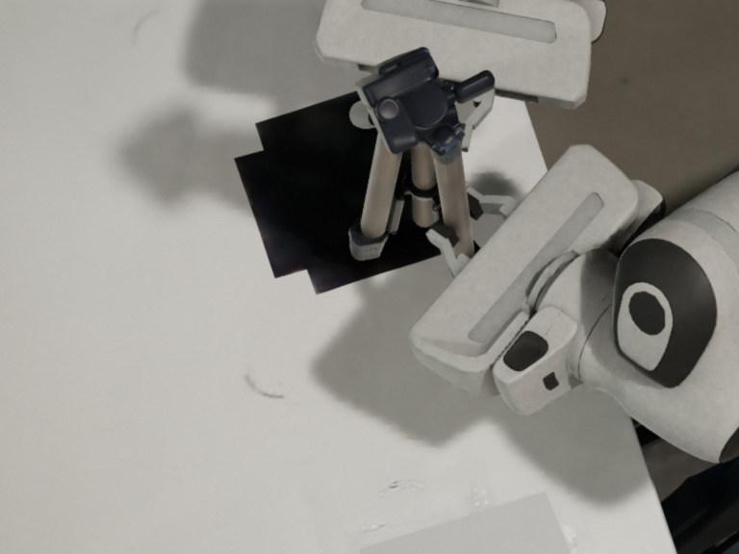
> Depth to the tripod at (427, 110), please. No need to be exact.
2.3 m
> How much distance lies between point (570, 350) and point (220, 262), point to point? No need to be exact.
0.4 m
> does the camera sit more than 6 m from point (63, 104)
no
